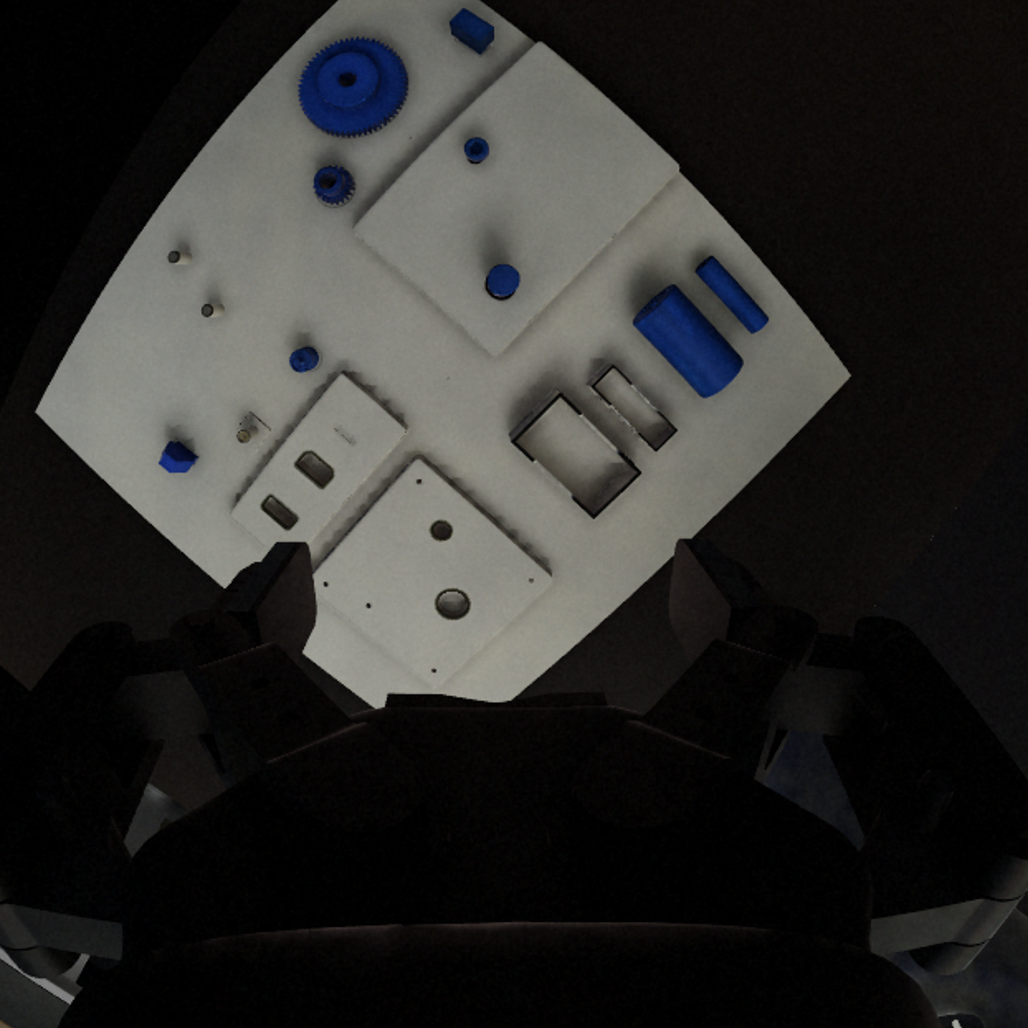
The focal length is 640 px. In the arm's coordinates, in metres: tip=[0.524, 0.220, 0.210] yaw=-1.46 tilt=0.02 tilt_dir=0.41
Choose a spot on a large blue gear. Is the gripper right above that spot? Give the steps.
Large blue gear: pixel (375, 106)
Where the gripper would land: (492, 414)
Offset right in the image ≈ -0.061 m
Offset up in the image ≈ 0.179 m
Image right, in the arm's axes = (cos(yaw), sin(yaw)) = (cos(-1.46), sin(-1.46)) = (0.111, -0.994)
Image up, in the arm's axes = (-sin(yaw), cos(yaw)) = (0.994, 0.111)
Move = offset right × image right + offset up × image up = -0.061 × (0.111, -0.994) + 0.179 × (0.994, 0.111) = (0.171, 0.081) m
Target = tip + move = (0.524, 0.220) + (0.171, 0.081) = (0.695, 0.301) m
Length of the move = √(0.171² + 0.081²) = 0.189 m
Lined up (within 0.02 m)? 0.189 ≥ 0.02, so no
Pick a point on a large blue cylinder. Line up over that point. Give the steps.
Large blue cylinder: pixel (701, 367)
Where the gripper would land: (492, 414)
Offset right in the image ≈ 0.113 m
Offset up in the image ≈ 0.032 m
Image right, in the arm's axes = (cos(yaw), sin(yaw)) = (cos(-1.46), sin(-1.46)) = (0.111, -0.994)
Image up, in the arm's axes = (-sin(yaw), cos(yaw)) = (0.994, 0.111)
Move = offset right × image right + offset up × image up = 0.113 × (0.111, -0.994) + 0.032 × (0.994, 0.111) = (0.044, -0.109) m
Target = tip + move = (0.524, 0.220) + (0.044, -0.109) = (0.568, 0.111) m
Length of the move = √(0.044² + (-0.109)²) = 0.118 m
Lined up before the move (within 0.02 m)? 0.118 ≥ 0.02, so no
